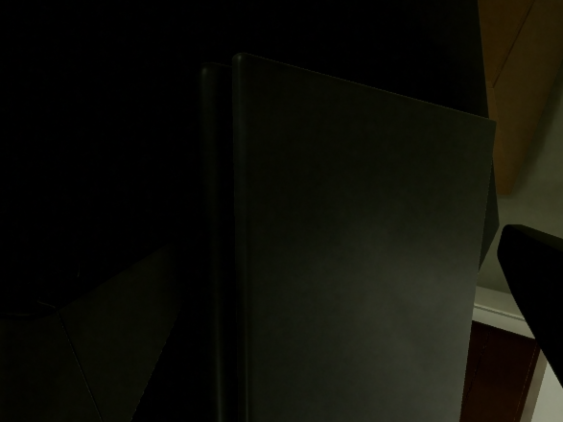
My hand camera: how far up or down to point <368, 102> from my aim? Don't use digits.
=> Three centimetres up.
lateral offset of point <442, 76> from the gripper fingers? Don't use digits.
=> Seven centimetres right.
hmm, point <294, 95>... left of my hand or right?
=> Left.
What lateral offset do the fingertips have to make up to be aligned with point <368, 102>? Don't use digits.
=> One centimetre right.
